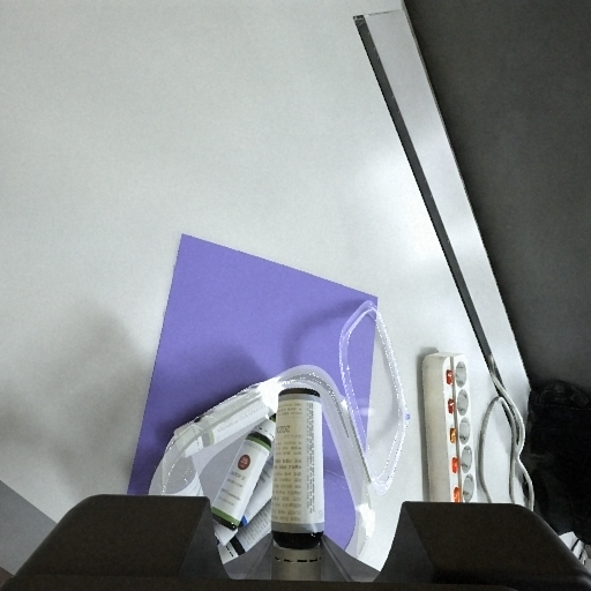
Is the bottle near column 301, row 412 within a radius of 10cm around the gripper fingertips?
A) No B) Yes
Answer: B) Yes
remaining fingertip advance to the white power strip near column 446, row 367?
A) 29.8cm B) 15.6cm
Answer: A) 29.8cm
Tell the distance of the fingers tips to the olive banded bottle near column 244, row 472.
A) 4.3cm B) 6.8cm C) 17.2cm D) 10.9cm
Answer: D) 10.9cm
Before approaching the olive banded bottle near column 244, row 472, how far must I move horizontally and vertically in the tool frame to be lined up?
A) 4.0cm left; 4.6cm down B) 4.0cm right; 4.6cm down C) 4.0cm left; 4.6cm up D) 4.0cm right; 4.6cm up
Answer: A) 4.0cm left; 4.6cm down
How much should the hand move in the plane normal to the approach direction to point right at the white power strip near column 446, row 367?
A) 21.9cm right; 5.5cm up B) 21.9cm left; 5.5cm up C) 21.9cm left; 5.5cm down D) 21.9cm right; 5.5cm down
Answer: D) 21.9cm right; 5.5cm down
